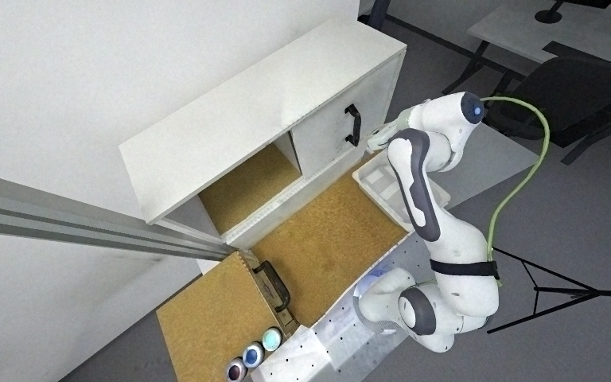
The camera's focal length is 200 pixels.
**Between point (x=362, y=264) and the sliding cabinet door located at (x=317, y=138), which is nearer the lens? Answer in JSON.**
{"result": "sliding cabinet door located at (x=317, y=138)"}

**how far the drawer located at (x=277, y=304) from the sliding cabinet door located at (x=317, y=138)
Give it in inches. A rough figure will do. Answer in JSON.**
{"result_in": 29}

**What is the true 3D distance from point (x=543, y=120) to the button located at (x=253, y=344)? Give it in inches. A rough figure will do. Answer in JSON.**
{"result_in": 40}

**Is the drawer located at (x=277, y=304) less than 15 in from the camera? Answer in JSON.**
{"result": false}

